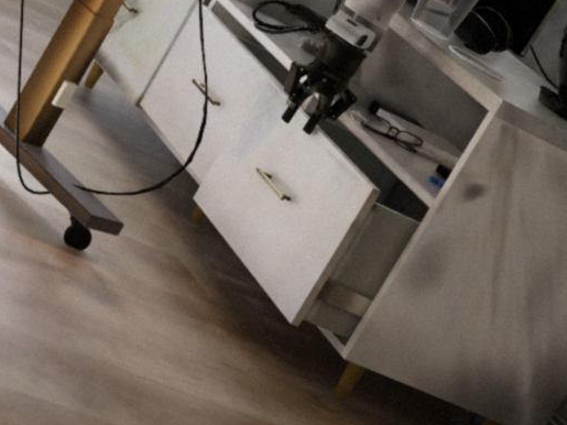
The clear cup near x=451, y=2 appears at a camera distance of four hundred eight centimetres.
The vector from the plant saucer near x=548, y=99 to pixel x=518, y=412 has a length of fifty-six centimetres.
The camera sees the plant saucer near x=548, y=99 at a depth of four hundred centimetres.
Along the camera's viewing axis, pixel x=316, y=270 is three hundred eighty-two centimetres out.
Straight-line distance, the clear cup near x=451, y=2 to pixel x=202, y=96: sixty-six centimetres.
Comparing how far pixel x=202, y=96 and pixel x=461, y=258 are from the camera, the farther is pixel x=202, y=96.
